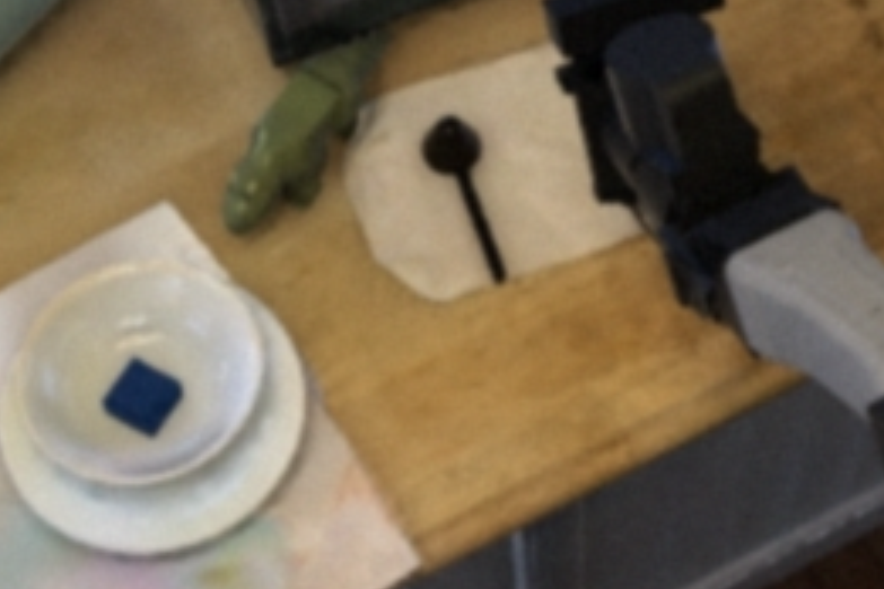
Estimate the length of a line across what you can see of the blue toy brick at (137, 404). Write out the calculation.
Actual size ≈ 3.7 cm
Edge pixels: (125, 426), (159, 370)
Apparent size = sqrt((159 - 125)^2 + (426 - 370)^2) = 66 px
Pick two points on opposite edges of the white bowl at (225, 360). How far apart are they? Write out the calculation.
Actual size ≈ 13.9 cm
Edge pixels: (16, 372), (264, 372)
Apparent size = 264 - 16 = 248 px
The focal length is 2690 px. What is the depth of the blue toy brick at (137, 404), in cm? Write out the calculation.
Distance = focal length * actual size / apparent size = 2690 * 3.7 / 66 = 150.8 cm
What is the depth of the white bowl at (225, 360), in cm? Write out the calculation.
Distance = focal length * actual size / apparent size = 2690 * 13.9 / 248 = 150.8 cm
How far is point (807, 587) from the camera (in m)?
2.46
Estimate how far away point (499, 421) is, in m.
1.56
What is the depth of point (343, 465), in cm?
154.3
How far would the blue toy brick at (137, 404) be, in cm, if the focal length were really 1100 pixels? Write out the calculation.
Distance = focal length * actual size / apparent size = 1100 * 3.7 / 66 = 61.7 cm
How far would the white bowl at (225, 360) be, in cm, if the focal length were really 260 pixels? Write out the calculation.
Distance = focal length * actual size / apparent size = 260 * 13.9 / 248 = 14.6 cm
